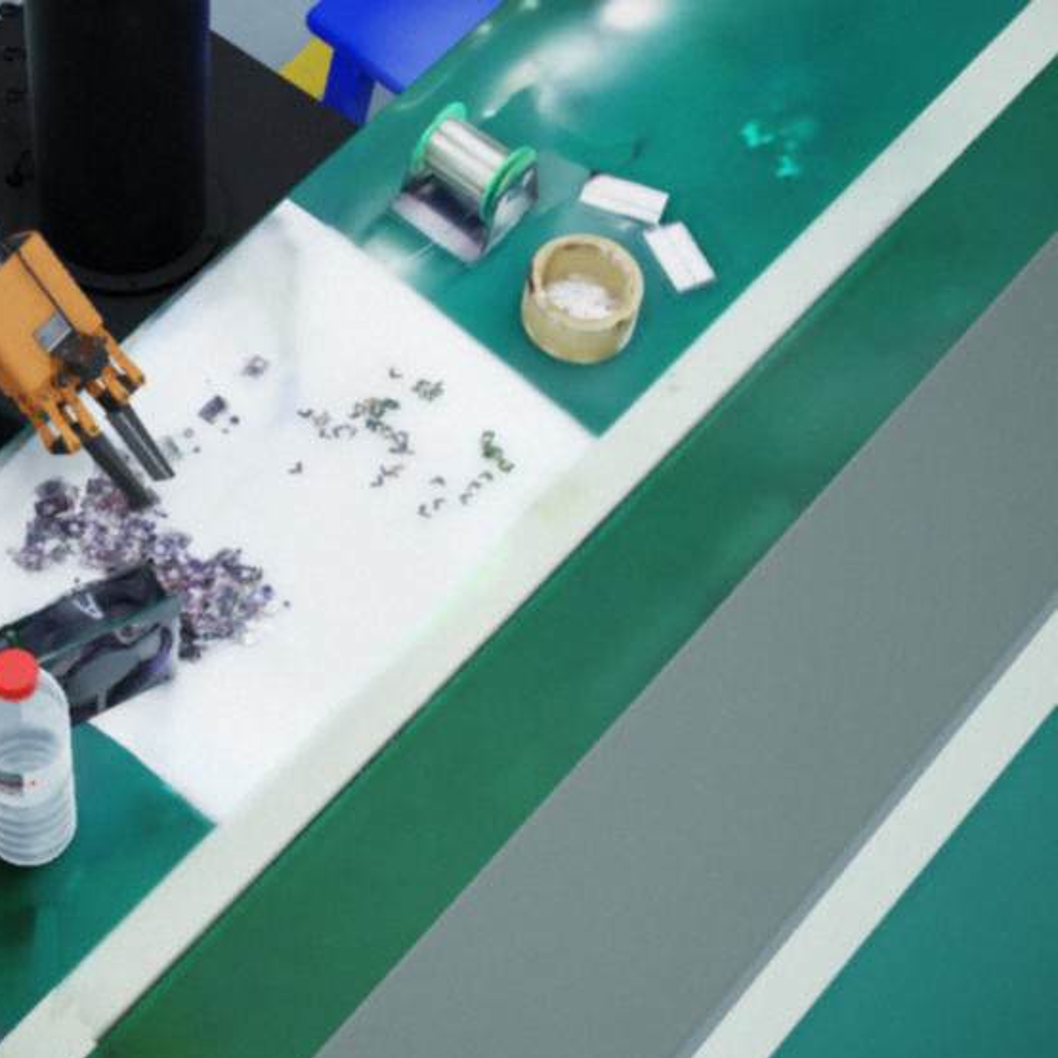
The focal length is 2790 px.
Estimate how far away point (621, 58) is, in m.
2.36
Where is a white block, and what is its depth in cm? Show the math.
Location: (621, 201)
Edge pixels: (584, 186), (662, 211)
Apparent size = sqrt((662 - 584)^2 + (211 - 186)^2) = 82 px
Actual size: about 6.7 cm
Distance = focal length * actual size / apparent size = 2790 * 6.7 / 82 = 228.0 cm
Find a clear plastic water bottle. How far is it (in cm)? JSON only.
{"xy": [21, 808], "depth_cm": 184.6}
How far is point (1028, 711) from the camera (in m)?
2.06
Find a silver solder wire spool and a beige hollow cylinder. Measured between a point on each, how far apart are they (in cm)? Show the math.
Silver solder wire spool: at (470, 167), depth: about 219.7 cm
Beige hollow cylinder: at (558, 314), depth: about 215.1 cm
Offset across the image: about 13.8 cm
Depth offset = 219.7 - 215.1 = 4.6 cm
Total distance = sqrt(offset across the image^2 + depth offset^2) = sqrt(13.8^2 + 4.6^2) = 14.5 cm
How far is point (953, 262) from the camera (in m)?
2.27
